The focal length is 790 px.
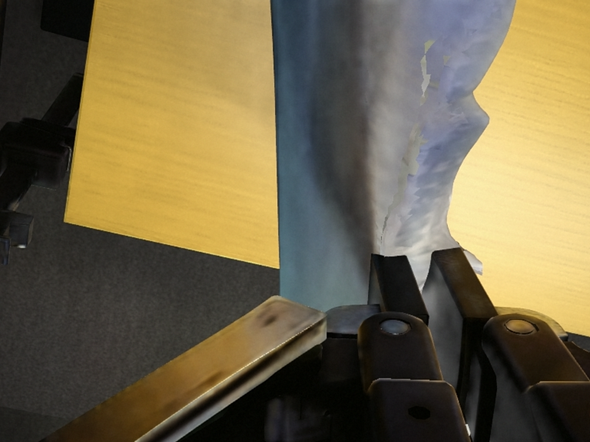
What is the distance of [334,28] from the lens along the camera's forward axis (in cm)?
16.3

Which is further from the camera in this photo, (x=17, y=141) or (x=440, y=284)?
(x=17, y=141)

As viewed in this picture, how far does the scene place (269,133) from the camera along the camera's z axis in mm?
426

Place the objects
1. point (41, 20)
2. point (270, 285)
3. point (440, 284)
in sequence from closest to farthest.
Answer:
point (440, 284), point (41, 20), point (270, 285)

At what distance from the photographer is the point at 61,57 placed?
1162mm

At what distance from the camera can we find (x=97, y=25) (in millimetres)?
396

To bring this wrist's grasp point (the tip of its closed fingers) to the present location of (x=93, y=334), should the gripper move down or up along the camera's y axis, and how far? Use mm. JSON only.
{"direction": "down", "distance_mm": 190}

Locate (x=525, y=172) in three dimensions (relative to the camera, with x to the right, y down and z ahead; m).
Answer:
(0.128, -0.027, 0.439)

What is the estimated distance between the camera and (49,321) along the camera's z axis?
4.611 ft

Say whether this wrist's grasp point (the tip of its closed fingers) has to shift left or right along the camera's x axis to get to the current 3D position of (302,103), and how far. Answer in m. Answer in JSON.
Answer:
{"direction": "left", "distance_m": 0.024}

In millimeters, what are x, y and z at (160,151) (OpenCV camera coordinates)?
(-74, -38, 431)

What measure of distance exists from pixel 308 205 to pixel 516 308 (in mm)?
61

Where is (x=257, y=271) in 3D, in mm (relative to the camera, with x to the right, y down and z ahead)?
(-64, 86, 1354)

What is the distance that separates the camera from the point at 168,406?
100mm

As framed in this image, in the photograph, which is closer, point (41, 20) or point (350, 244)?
point (350, 244)

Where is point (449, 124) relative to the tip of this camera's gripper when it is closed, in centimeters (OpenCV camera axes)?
(0.4, -3.2, -2.6)

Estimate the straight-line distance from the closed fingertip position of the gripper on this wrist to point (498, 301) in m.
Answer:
0.325

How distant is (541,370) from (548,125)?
1.087 ft

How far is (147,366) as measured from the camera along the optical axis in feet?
4.788

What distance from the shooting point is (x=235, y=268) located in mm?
1351

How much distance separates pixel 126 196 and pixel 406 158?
1.028 feet

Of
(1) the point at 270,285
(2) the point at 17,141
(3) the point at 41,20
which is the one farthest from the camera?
(1) the point at 270,285

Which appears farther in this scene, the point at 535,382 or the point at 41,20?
the point at 41,20

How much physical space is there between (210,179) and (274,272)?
92.2 cm

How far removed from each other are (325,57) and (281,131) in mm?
38

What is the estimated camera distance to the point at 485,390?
12.9cm

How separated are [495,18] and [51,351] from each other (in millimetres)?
1414
